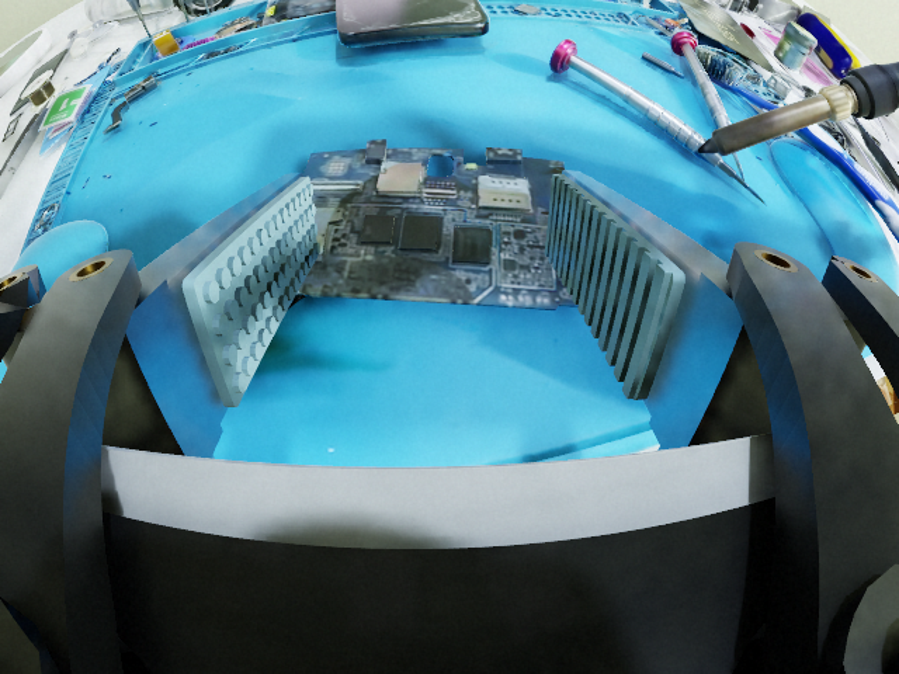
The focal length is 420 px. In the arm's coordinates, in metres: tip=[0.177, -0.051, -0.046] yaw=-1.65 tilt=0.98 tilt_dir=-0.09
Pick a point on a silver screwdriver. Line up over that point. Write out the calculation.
Silver screwdriver: at (559, 55)
Where the gripper would land: (432, 252)
Error right in the picture: about 0.057 m
Error up in the picture: about 0.103 m
Picture right, in the arm's axes = (cos(yaw), sin(yaw)) = (cos(-1.65), sin(-1.65)) = (-0.079, -0.997)
Picture up, in the arm's axes = (-sin(yaw), cos(yaw)) = (0.997, -0.079)
Move = error right * picture right + error up * picture up = 0.057 * (-0.079, -0.997) + 0.103 * (0.997, -0.079) = (0.098, -0.065) m
Target = tip + move = (0.177, -0.051) + (0.098, -0.065) = (0.275, -0.116) m
Length of the move = sqrt(0.098^2 + (-0.065)^2) = 0.118 m
Lined up before moving (within 0.02 m)? 0.118 >= 0.02, so no
